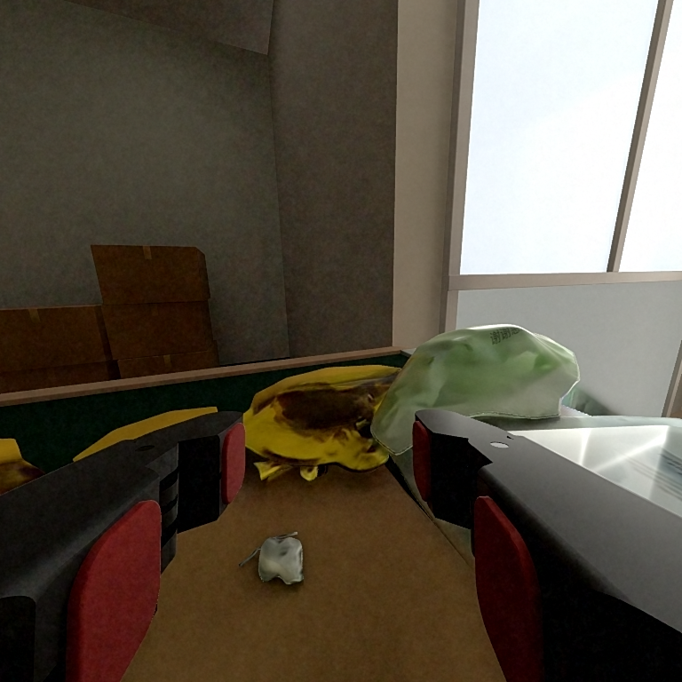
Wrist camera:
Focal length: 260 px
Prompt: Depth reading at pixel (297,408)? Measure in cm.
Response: 27.3 centimetres

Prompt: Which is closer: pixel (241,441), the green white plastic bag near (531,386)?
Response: pixel (241,441)

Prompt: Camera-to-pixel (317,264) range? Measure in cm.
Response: 152.0 centimetres

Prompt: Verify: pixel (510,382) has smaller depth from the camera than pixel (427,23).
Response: yes

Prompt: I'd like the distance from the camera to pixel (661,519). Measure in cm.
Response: 5.4 centimetres

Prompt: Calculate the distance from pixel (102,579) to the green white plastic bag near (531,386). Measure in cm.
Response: 37.1 centimetres

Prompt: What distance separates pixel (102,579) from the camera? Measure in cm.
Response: 5.2 centimetres

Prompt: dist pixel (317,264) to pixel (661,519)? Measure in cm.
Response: 156.1 centimetres

